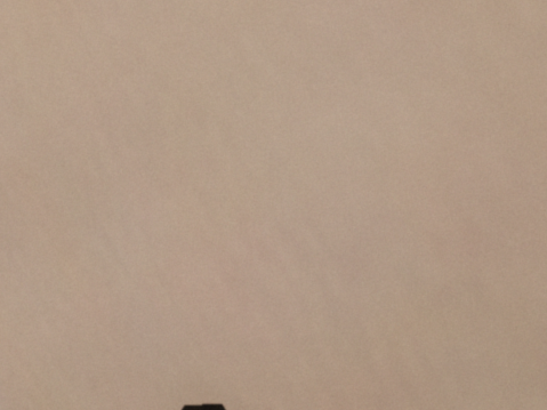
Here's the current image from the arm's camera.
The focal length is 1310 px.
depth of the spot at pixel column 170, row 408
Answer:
approximately 143 millimeters
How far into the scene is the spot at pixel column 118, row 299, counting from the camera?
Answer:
approximately 141 millimeters
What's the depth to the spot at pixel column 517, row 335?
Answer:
approximately 95 millimeters
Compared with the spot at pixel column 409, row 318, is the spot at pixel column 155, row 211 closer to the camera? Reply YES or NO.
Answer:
NO
